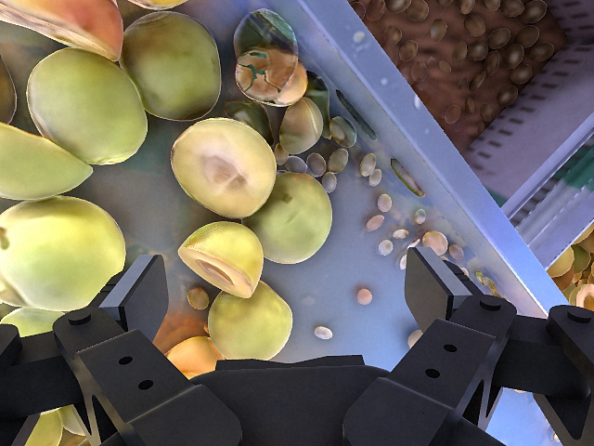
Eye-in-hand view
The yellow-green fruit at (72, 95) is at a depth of 7.6 inches.
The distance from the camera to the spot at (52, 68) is 7.6 inches.
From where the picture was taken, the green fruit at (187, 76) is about 8.2 inches away.
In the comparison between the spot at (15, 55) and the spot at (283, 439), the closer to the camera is the spot at (283, 439).
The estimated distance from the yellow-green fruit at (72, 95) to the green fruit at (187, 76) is 2.1 inches.
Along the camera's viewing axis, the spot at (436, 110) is 20.6 inches out.
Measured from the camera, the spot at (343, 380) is 3.2 inches away.
